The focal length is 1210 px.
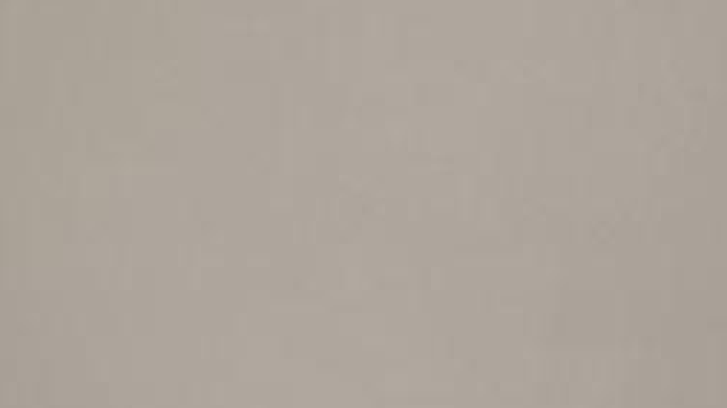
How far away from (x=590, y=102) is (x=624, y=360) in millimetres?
26

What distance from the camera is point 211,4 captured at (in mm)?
124

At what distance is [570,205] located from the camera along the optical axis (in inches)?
4.77

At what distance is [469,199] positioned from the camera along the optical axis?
12.1cm

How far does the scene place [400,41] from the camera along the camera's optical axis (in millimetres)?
123

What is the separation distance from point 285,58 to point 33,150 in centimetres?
2.7

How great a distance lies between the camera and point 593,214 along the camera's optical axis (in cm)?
12.1

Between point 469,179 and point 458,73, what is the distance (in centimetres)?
1.1

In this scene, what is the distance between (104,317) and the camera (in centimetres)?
12.1

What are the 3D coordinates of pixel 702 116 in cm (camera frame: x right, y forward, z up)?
(3.4, 12.2, 0.9)

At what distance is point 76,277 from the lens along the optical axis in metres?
0.121

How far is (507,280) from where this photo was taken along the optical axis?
0.395 feet

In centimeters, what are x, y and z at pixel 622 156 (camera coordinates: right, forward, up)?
(2.6, 12.2, 0.5)

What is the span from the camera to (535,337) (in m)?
0.120

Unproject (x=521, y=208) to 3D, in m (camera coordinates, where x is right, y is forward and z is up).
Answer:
(0.016, 0.121, 0.000)
